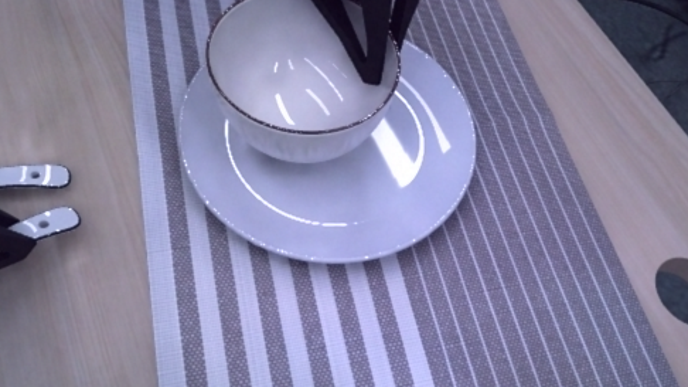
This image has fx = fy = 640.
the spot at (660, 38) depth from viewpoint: 1.486 meters
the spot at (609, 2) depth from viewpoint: 1.533 meters
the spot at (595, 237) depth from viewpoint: 0.434 meters
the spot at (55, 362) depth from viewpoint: 0.358 meters
